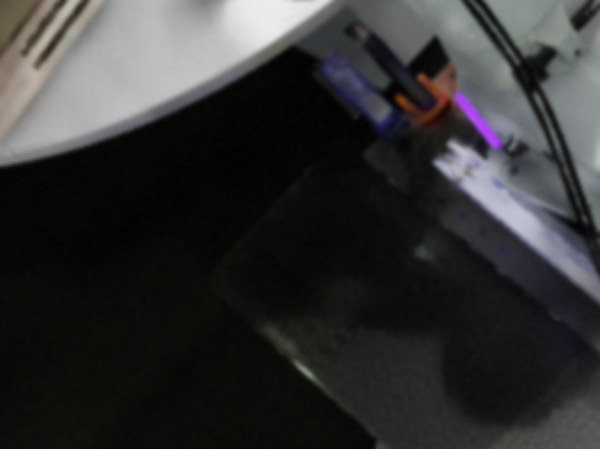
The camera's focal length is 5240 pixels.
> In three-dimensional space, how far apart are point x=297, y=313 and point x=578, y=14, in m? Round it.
Best guess: 0.4 m.
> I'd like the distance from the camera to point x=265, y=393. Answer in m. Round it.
Looks like 4.8 m.
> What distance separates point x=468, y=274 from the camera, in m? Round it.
It's about 3.8 m away.
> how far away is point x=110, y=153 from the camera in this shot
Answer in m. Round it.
Depth: 5.1 m.
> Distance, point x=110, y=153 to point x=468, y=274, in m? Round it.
approx 1.3 m
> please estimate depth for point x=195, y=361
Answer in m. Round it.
Maybe 4.9 m.
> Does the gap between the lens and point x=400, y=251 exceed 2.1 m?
Yes
